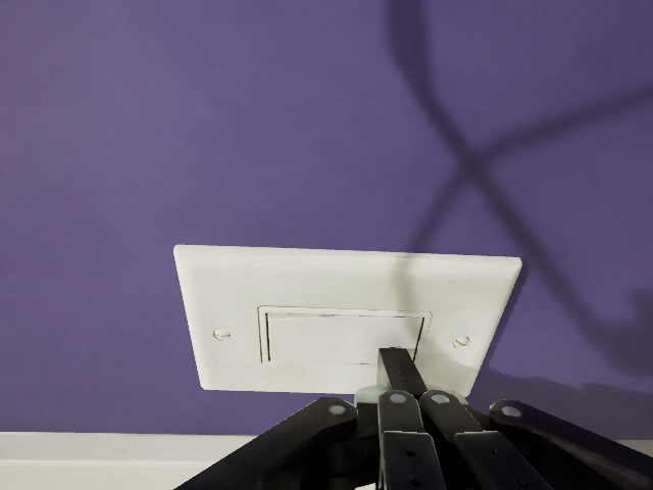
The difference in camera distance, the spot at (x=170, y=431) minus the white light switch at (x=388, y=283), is 63 millimetres.
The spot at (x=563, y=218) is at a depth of 142 millimetres.
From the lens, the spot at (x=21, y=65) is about 112 millimetres away.
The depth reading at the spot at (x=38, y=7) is 104 millimetres.
